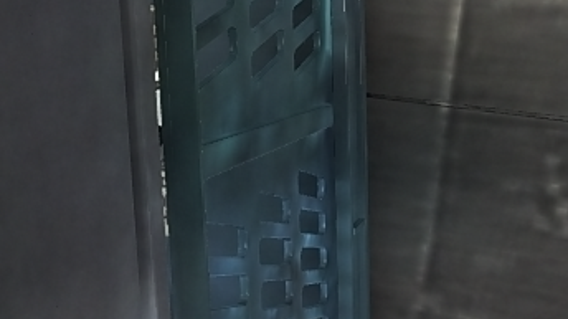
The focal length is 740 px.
Q1. Along the viewing direction, how far away is the point at [42, 19]? Tell me briefly.
A1. 7.5 cm, roughly.

Q2. how far away is the point at [56, 301] from the camera in this shot
Tell me briefly.
A2. I'd say 7.8 cm.

Q3. Please tell me the depth of the point at [205, 131] as seen from the camera. Tell me briefly.
A3. Somewhere near 12.7 cm.

Q4. distance from camera to the point at [301, 151]? Tell me briefly.
A4. About 17.6 cm from the camera.

